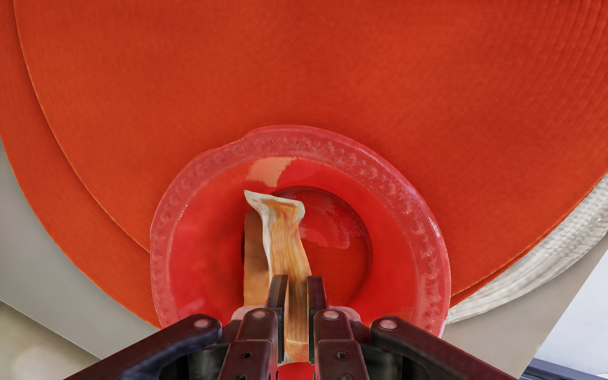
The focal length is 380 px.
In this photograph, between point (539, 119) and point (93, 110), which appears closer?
point (539, 119)

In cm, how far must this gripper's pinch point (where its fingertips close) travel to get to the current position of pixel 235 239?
7.0

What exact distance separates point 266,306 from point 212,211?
3.05 inches

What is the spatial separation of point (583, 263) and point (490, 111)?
0.354ft

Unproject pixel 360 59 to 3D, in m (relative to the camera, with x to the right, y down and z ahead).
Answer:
(0.031, -0.071, 0.205)

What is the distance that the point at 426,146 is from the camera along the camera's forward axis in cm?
20.6

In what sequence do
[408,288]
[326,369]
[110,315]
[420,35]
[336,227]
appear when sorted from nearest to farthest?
[326,369] < [408,288] < [420,35] < [336,227] < [110,315]

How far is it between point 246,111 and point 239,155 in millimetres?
57

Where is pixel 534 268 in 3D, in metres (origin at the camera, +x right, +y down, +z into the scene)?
(0.133, 0.046, 0.218)

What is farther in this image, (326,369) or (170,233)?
(170,233)

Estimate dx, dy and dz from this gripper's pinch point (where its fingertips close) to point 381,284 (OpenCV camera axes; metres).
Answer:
(0.045, 0.002, 0.030)

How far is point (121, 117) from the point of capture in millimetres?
237

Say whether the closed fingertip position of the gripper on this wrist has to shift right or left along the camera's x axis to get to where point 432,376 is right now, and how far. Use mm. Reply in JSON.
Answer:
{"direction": "right", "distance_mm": 39}

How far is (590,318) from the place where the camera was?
507mm

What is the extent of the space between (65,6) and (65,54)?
29 mm

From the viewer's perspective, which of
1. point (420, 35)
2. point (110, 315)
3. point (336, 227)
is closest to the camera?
point (420, 35)

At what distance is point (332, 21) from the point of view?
0.670ft

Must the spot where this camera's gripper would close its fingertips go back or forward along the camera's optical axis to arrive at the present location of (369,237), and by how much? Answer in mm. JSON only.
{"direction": "forward", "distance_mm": 43}

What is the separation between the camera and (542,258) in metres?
0.216

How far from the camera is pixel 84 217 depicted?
257 millimetres

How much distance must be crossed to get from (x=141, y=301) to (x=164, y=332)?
16.0 cm

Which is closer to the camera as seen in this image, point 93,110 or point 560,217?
point 560,217

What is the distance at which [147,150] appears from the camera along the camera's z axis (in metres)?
0.238

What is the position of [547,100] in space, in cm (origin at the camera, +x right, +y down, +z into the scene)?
(12.5, -4.6, 19.3)

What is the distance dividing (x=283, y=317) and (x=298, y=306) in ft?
0.112

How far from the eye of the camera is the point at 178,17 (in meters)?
0.220

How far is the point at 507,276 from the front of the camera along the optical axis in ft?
0.722
